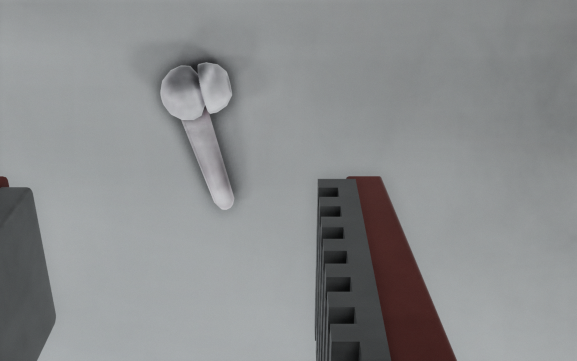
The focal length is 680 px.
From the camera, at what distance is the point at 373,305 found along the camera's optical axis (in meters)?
0.053

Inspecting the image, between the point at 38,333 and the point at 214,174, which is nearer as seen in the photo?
the point at 38,333

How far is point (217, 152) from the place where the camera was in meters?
0.115

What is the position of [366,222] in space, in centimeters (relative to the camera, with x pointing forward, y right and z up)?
(6.5, 0.7, -0.4)

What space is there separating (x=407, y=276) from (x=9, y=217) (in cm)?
3.9

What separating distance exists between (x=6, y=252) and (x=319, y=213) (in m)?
0.031

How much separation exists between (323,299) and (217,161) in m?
0.057

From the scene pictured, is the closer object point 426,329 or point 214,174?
point 426,329

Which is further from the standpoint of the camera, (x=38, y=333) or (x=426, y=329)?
(x=38, y=333)

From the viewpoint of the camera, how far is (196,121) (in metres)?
0.109

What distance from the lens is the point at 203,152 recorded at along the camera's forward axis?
113 mm

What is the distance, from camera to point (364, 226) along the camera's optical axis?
0.207 ft

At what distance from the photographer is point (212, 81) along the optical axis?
104 mm

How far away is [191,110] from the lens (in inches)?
4.13

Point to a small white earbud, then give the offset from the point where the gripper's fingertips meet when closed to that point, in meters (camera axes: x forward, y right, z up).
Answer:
(212,88), offset (0.027, 0.001, 0.022)

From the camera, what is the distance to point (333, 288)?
56mm

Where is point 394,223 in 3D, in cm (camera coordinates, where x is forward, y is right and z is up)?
(6.4, 1.0, -0.4)
